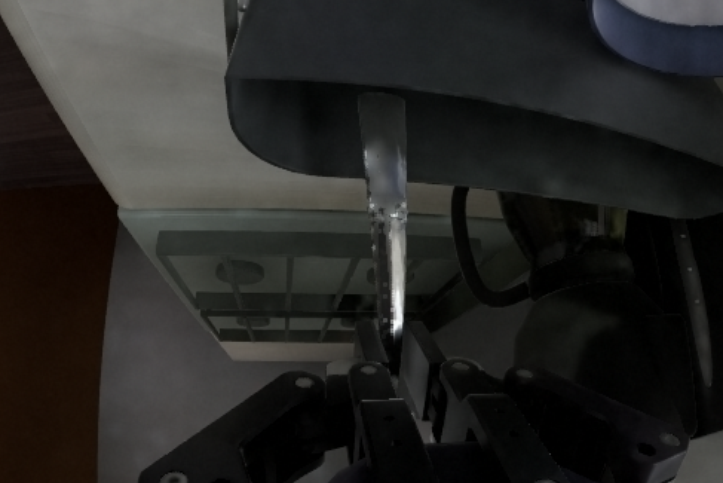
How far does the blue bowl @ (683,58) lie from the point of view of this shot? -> The camera is 0.16 m from the blue bowl @ (683,58).
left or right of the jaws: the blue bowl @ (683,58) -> Right, as far as I can tell.
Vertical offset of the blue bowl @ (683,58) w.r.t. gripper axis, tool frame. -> The blue bowl @ (683,58) is 0.14 m up.
